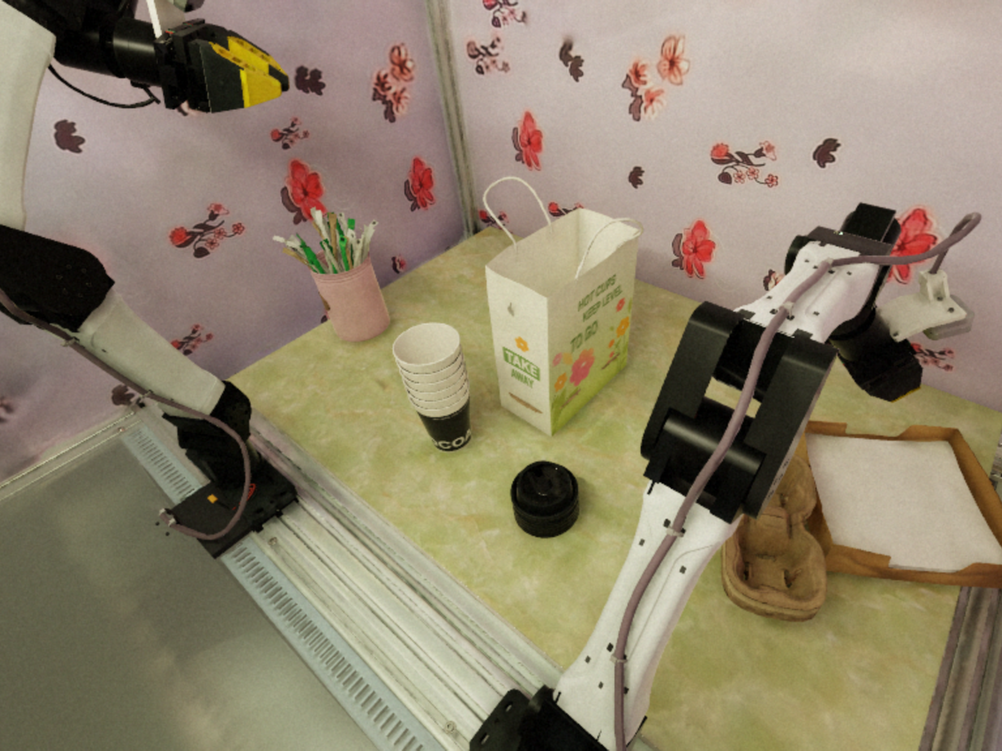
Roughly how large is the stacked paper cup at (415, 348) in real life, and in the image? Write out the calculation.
True size ≈ 9.2 cm
Edge pixels: (392, 348), (459, 348)
Apparent size = 459 − 392 = 67 px
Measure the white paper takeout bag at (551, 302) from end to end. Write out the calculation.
True size ≈ 32.2 cm
Edge pixels: (535, 426), (563, 216)
Apparent size = √((563 − 535)² + (426 − 216)²) = 212 px
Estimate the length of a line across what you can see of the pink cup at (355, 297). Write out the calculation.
True size ≈ 10.4 cm
Edge pixels: (325, 308), (380, 290)
Apparent size = √((380 − 325)² + (308 − 290)²) = 58 px
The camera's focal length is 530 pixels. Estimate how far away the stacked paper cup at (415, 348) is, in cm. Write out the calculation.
Distance = focal length × true size ÷ apparent size = 530 × 9.2 ÷ 67 = 72.8 cm
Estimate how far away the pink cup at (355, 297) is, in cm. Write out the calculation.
Distance = focal length × true size ÷ apparent size = 530 × 10.4 ÷ 58 = 95.0 cm
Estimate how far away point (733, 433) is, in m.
0.299
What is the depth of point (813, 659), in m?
0.576
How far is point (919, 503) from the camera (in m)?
0.675
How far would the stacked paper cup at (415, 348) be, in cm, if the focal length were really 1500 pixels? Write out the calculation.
Distance = focal length × true size ÷ apparent size = 1500 × 9.2 ÷ 67 = 206.0 cm
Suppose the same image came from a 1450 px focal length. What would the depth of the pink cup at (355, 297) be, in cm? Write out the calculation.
Distance = focal length × true size ÷ apparent size = 1450 × 10.4 ÷ 58 = 260.0 cm
